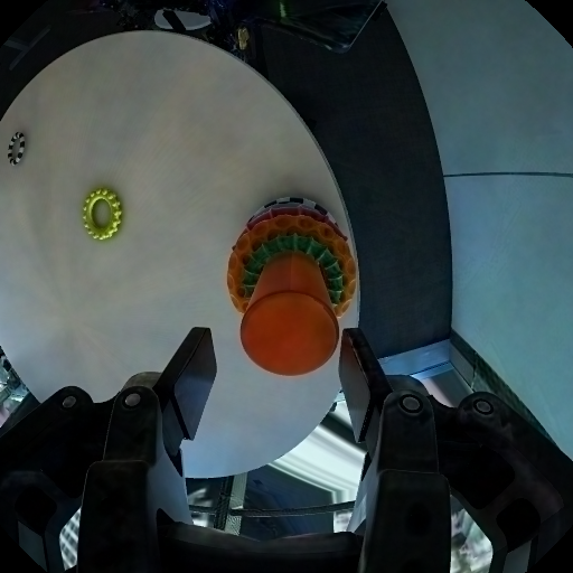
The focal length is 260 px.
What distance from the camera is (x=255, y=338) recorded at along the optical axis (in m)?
0.099

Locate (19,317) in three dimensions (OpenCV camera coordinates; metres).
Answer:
(-0.581, 0.067, 0.339)

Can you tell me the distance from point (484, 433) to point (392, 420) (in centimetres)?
2.3

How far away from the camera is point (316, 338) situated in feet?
0.322

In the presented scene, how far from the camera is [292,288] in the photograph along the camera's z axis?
9.6 centimetres

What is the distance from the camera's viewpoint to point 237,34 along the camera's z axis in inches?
9.80

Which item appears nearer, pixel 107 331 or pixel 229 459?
pixel 107 331

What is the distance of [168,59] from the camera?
202mm

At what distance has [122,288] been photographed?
305 mm

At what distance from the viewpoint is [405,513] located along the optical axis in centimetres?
2.3

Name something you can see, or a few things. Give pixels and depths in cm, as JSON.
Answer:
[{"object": "yellow-green ring", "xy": [111, 197], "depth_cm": 25.2}, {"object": "orange stake", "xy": [289, 334], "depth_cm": 9.8}, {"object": "green ring", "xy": [266, 249], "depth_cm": 14.8}]

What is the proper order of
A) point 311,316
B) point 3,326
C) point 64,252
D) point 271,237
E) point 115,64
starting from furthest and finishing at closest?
point 3,326, point 64,252, point 115,64, point 271,237, point 311,316

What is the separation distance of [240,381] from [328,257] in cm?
26.8

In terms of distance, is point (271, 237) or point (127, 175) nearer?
point (271, 237)

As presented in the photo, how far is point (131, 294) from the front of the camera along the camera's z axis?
1.010 ft

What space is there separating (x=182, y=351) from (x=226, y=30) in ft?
1.459

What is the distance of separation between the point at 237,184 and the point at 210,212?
43mm

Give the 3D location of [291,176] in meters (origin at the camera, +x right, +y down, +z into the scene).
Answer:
(0.005, -0.117, 0.255)
